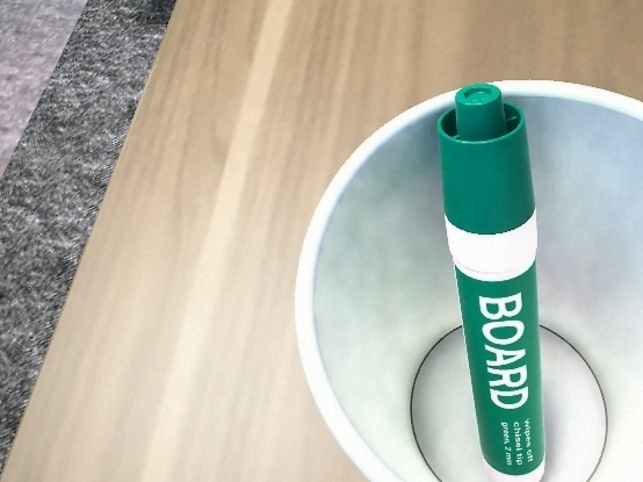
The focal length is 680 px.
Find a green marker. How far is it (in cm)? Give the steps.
Pixel: (511, 403)
Edge pixels: (466, 354), (540, 349)
Apparent size = √((540 - 466)² + (354 - 349)²) = 74 px
Physical size ≈ 1.7 cm
Depth = focal length · physical size / apparent size = 680 · 1.7 / 74 = 15.6 cm
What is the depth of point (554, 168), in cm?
15.8
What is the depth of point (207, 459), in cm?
21.9
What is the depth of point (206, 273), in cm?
25.6
